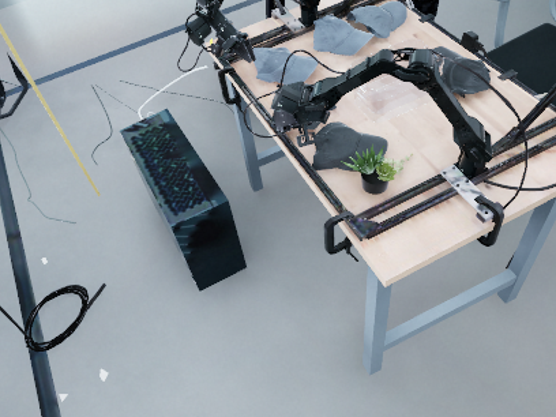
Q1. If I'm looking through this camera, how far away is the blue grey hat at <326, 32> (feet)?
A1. Around 6.2 feet

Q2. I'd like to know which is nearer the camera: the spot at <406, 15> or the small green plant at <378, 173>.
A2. The small green plant at <378, 173>

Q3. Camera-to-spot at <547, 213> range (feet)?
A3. Around 5.5 feet

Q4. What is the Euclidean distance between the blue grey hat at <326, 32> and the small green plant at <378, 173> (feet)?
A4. Around 2.4 feet

